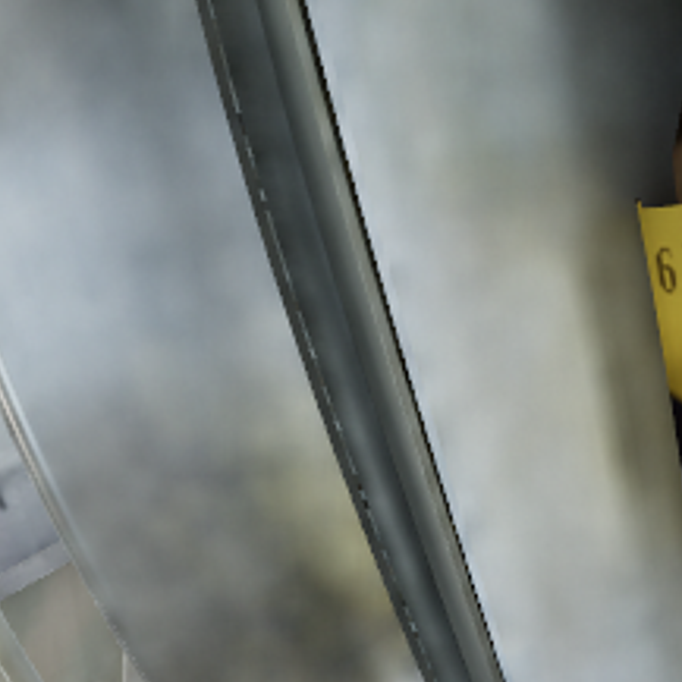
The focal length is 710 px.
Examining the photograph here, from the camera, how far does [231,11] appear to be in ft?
0.672

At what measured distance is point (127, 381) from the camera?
199mm

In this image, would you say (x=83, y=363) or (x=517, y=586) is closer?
(x=83, y=363)

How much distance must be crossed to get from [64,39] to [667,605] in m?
0.282

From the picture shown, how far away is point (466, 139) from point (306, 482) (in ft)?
0.373

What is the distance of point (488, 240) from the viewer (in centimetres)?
20.0

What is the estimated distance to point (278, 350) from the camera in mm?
216

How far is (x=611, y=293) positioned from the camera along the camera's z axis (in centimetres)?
21.2

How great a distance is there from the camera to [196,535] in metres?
0.208

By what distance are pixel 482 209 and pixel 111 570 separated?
0.491 ft

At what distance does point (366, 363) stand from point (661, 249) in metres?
0.101

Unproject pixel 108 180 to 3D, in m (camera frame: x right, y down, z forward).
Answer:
(-0.066, -0.047, 0.193)

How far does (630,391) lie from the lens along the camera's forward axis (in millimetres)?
218

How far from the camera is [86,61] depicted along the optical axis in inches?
7.39

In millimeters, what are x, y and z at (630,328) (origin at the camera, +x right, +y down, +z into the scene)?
(92, -6, 215)
